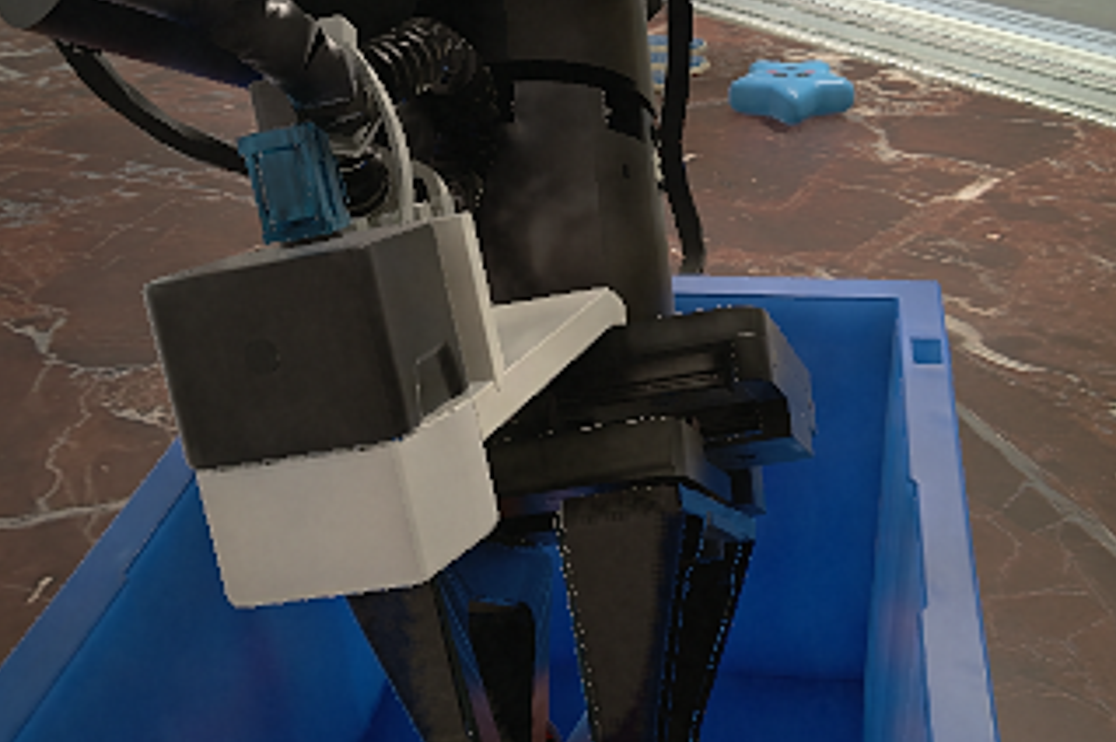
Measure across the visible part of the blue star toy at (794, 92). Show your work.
True size ≈ 6.5 cm
Edges: (727, 92), (852, 92)
Size in the image = 852 - 727 = 125 px
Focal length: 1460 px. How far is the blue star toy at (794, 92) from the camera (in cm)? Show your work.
Depth = focal length × true size / size in the image = 1460 × 6.5 / 125 = 75.9 cm
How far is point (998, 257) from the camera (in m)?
0.61
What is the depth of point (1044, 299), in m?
0.57
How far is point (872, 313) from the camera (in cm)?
33.0
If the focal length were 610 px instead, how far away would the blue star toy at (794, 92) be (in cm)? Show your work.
Depth = focal length × true size / size in the image = 610 × 6.5 / 125 = 31.7 cm
